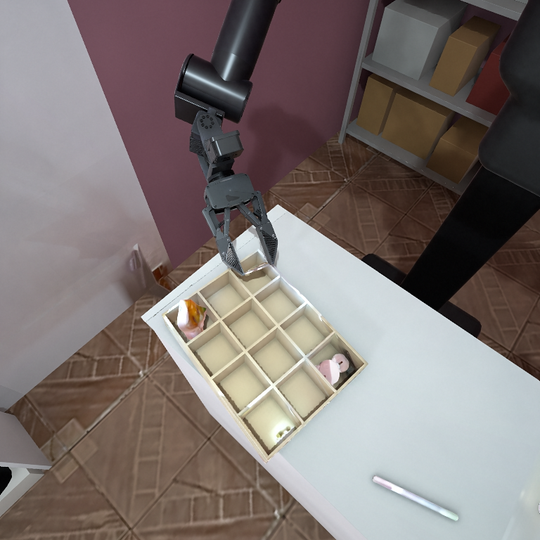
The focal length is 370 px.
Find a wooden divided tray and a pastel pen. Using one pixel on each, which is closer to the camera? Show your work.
Wooden divided tray: at (254, 351), depth ≈ 63.3 cm
Pastel pen: at (410, 496), depth ≈ 53.7 cm
Depths: 53.7 < 63.3
Answer: pastel pen
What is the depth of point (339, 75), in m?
2.028
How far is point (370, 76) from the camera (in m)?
2.061
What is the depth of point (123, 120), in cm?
113.8
